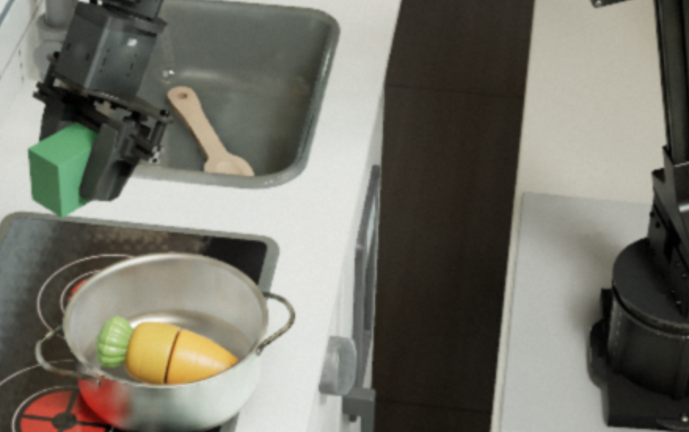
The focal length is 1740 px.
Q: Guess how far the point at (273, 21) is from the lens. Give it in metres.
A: That's 1.41 metres.
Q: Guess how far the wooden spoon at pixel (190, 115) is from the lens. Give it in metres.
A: That's 1.39 metres.
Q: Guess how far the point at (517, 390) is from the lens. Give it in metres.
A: That's 1.24 metres.
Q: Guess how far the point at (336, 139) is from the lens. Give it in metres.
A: That's 1.28 metres.
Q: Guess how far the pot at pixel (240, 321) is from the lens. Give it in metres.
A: That's 1.09 metres.
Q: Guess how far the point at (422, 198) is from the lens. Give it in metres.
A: That's 2.14 metres.
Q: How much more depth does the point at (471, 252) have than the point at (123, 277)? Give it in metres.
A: The point at (471, 252) is farther by 0.98 metres.
